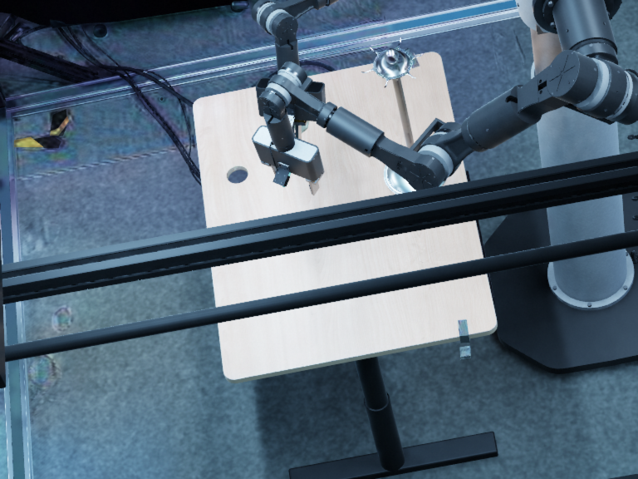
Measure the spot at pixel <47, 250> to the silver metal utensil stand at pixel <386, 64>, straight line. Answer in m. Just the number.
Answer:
1.46
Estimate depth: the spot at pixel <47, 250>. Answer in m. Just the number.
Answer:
5.51
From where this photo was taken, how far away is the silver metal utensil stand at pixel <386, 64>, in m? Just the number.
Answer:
4.40
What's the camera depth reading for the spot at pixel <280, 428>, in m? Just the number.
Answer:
5.10
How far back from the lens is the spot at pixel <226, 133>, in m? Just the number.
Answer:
4.87
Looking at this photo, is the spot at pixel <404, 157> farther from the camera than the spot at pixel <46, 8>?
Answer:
Nope.
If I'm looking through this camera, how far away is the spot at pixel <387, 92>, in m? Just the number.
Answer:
4.87
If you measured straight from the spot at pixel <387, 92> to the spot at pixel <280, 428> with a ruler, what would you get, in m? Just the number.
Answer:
0.87
